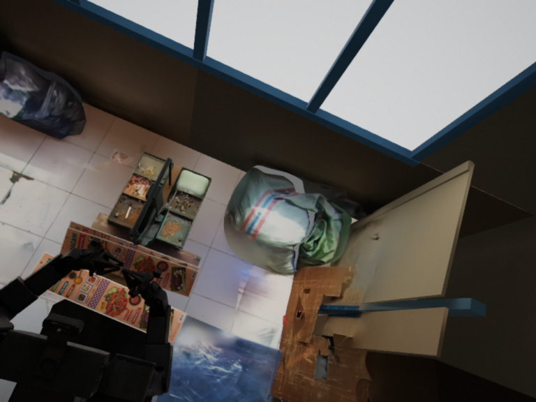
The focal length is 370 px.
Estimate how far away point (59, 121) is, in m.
2.21
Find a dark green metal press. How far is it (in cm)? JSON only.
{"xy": [148, 234], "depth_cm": 160.6}
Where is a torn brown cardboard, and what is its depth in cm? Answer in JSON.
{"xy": [288, 389], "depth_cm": 206.2}
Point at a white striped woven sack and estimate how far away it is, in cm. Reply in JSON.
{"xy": [269, 237], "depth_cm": 219.2}
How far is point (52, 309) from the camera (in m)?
1.80
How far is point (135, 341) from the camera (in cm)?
184.9
